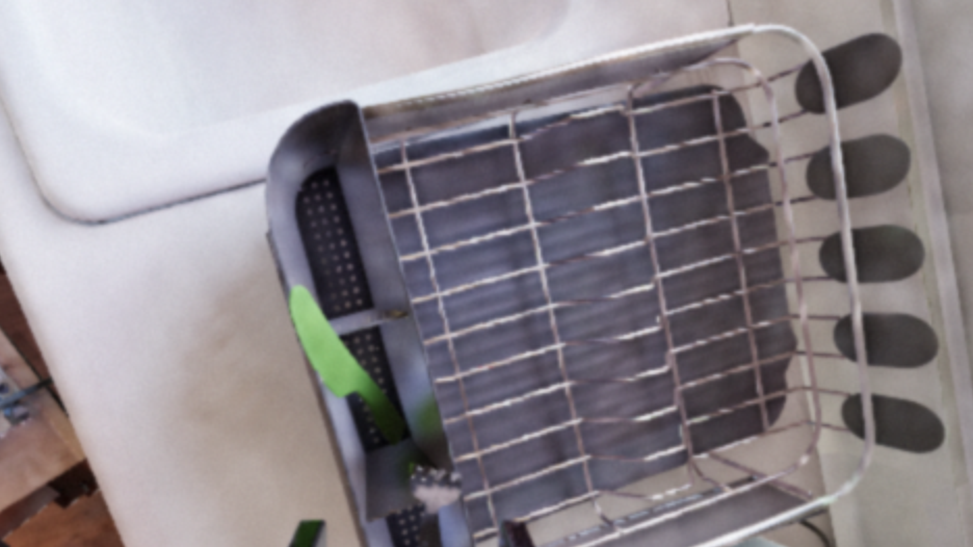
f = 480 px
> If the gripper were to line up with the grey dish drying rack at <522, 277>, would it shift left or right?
Right.
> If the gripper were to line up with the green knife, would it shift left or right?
Left.
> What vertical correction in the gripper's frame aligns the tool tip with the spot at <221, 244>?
9.4 cm up.
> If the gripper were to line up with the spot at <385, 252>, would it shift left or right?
Left.
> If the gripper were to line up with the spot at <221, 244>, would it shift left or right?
Left.
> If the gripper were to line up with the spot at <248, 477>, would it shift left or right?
Left.
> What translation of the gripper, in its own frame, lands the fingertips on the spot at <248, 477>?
13.1 cm left; 8.4 cm down; 22.9 cm forward.
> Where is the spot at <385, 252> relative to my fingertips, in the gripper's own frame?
1.5 cm left; 8.5 cm up; 12.2 cm forward.
